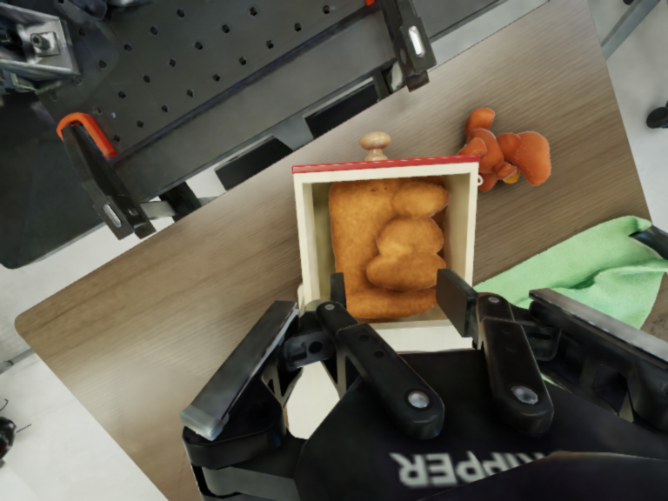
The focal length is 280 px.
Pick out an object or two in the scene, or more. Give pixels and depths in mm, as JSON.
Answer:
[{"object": "orange plush toy", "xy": [537, 163], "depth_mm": 227}]

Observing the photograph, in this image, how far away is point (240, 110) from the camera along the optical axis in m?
0.247

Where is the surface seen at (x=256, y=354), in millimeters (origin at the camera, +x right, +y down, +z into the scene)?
(-24, 32, 87)

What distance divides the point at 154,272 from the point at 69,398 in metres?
1.368

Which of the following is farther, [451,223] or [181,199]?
[181,199]

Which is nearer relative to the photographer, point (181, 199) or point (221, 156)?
point (221, 156)

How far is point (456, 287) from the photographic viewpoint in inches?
5.43

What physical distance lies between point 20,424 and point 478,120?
6.232ft

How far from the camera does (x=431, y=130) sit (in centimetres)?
26.0

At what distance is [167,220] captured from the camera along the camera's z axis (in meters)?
0.994

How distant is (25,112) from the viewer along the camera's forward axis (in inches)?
9.75

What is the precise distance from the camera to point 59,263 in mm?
1030

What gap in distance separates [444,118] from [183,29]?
227 millimetres

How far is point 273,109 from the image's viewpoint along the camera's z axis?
24.7 cm

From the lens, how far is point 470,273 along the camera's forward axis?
19.2 cm

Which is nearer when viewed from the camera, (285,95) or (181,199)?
(285,95)

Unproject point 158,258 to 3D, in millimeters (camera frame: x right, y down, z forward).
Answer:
(-177, 8, 287)

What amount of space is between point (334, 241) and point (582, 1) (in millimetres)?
287
